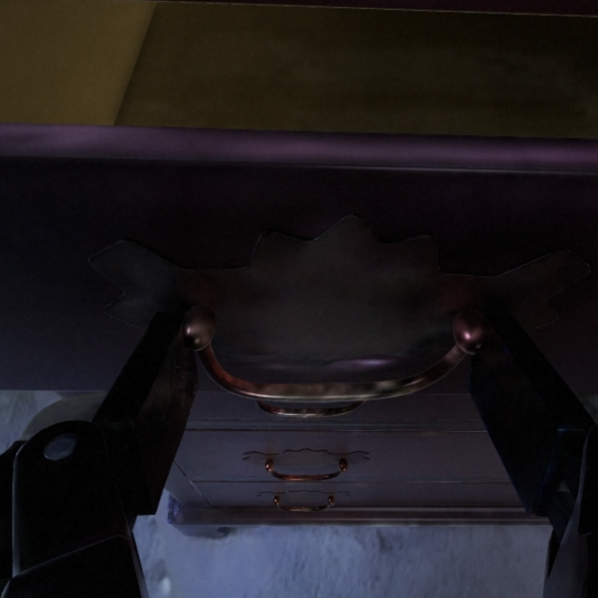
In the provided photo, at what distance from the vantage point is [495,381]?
0.099m

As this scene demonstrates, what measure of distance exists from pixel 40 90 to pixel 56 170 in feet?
0.338

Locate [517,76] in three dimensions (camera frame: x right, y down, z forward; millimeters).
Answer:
(110, -112, 236)

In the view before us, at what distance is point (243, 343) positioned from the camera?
0.122 metres

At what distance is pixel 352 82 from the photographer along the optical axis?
23.1cm

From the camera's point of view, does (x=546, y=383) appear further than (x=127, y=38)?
No

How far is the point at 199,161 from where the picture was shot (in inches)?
2.90

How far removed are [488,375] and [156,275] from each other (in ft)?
0.240

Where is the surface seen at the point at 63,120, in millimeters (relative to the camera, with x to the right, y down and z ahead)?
(-83, -63, 170)

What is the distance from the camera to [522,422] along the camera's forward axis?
0.086 m

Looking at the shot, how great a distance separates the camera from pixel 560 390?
81 mm

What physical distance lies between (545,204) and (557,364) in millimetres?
72

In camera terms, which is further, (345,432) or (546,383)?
(345,432)

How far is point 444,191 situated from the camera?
77 millimetres

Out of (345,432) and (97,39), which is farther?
(345,432)

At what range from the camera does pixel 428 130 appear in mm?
212

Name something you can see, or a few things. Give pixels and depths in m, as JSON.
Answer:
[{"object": "dresser drawer", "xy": [430, 451], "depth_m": 0.377}]
